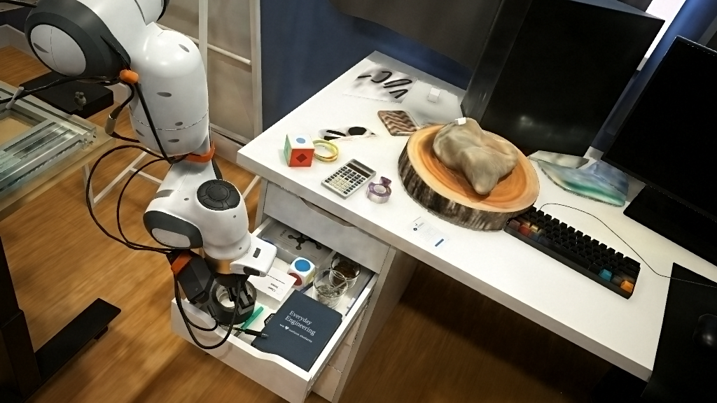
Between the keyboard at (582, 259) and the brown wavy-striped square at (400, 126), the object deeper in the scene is the brown wavy-striped square.
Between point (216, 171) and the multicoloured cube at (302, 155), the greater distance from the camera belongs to the multicoloured cube at (302, 155).
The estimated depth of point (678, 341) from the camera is 116 centimetres.
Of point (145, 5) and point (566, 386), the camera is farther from point (566, 386).
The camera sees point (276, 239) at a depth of 142 centimetres.
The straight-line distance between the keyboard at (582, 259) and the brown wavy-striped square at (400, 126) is 57 centimetres.
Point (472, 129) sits 135 centimetres from the camera.
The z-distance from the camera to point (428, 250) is 120 centimetres.
